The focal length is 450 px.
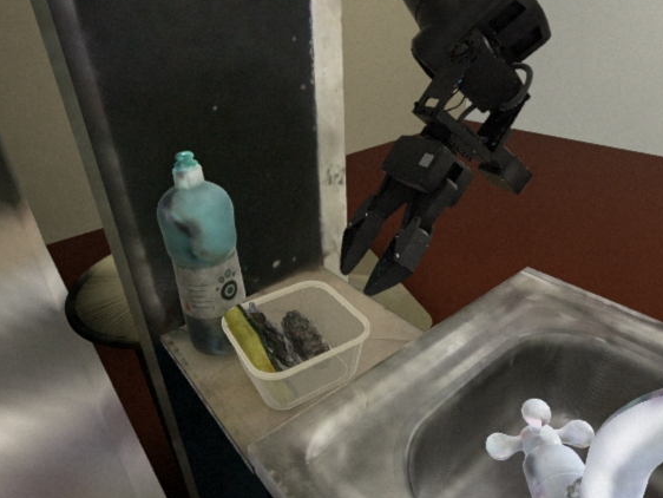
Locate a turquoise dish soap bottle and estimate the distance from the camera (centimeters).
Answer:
(198, 262), 50.1 centimeters

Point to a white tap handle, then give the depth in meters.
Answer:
(537, 418), 0.221 meters

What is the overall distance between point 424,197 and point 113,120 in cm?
34.4

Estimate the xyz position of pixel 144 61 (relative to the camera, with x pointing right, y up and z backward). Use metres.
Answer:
(-0.202, 0.202, -0.476)

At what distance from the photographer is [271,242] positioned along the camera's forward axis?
2.227ft

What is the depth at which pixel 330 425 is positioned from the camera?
463mm

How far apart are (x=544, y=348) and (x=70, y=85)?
0.672 metres

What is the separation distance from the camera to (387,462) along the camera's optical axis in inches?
16.90

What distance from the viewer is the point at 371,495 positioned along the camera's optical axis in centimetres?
40.2

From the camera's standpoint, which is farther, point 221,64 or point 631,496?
point 221,64

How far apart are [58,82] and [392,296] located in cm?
168.5

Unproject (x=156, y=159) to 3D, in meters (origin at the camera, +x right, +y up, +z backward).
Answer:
(-0.207, 0.105, -0.522)

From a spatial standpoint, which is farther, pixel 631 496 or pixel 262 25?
pixel 262 25

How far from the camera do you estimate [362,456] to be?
435 millimetres

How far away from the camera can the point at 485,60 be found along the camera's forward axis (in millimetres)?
438

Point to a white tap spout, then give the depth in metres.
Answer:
[623,473], 0.156 metres

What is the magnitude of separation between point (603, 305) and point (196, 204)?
0.541 meters

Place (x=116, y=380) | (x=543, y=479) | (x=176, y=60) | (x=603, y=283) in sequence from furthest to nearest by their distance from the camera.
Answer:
(x=603, y=283), (x=116, y=380), (x=176, y=60), (x=543, y=479)

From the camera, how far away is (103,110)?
46.8cm

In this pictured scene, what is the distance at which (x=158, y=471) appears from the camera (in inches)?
52.15
